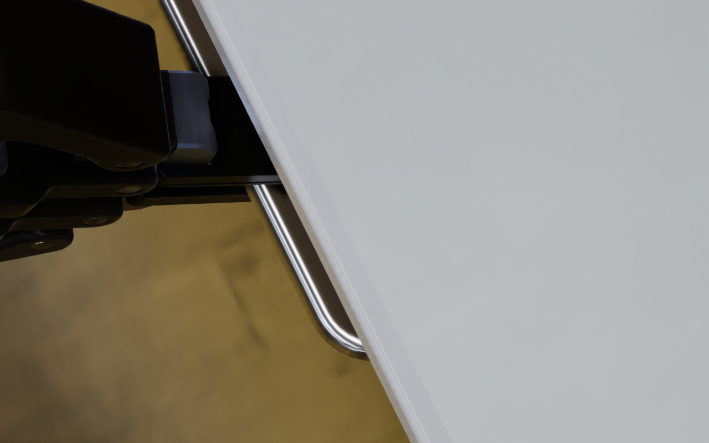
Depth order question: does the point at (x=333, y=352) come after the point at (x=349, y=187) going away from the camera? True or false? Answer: true
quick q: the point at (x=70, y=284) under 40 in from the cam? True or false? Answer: false
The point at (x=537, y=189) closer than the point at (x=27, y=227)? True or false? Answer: true
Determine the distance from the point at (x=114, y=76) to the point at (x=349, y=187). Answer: ~3.3 in
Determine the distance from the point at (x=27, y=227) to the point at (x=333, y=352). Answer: ~29.6 in
